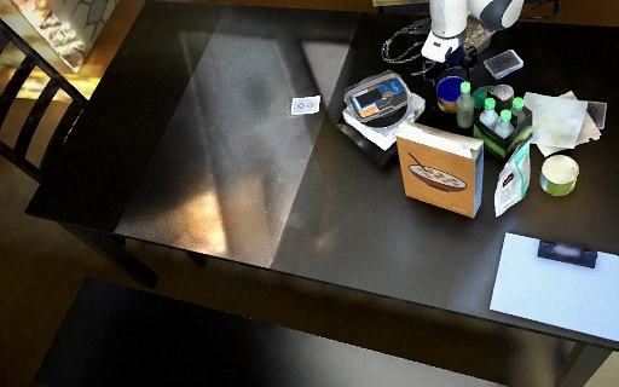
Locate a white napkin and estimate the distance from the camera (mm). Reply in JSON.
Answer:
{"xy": [551, 119], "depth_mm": 1590}

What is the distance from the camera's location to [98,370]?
6.140ft

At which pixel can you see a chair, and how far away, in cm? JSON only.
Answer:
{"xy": [79, 104], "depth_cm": 231.1}

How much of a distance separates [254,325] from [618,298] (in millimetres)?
1026

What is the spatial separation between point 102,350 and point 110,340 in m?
0.039

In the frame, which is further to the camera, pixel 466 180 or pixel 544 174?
pixel 544 174

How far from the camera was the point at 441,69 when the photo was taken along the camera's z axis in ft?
5.192

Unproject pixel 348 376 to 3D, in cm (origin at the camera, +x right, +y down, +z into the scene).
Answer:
(11.4, 53.1, 168.1)

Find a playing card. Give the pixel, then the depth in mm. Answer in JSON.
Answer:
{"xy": [302, 108], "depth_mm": 1819}

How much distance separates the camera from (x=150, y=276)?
2.440 meters

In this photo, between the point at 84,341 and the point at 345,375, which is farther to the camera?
the point at 84,341

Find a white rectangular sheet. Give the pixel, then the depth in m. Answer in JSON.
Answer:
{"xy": [593, 301], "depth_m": 1.335}

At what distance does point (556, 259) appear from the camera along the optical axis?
1391 mm

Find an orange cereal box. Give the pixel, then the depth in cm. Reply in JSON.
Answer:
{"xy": [439, 171], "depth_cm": 138.6}

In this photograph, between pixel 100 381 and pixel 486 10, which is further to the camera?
pixel 100 381

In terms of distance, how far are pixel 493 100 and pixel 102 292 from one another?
4.683 feet

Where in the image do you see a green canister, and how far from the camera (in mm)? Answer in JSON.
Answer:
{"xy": [565, 171], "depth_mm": 1450}

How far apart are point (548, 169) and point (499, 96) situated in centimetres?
22.5

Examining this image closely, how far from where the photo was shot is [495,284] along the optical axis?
140.6 cm

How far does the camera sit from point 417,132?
1316 mm

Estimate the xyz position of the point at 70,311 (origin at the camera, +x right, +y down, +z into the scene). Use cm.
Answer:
(-82.6, 40.8, 200.5)

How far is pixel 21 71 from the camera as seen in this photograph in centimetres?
206.6

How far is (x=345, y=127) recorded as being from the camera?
1708 mm
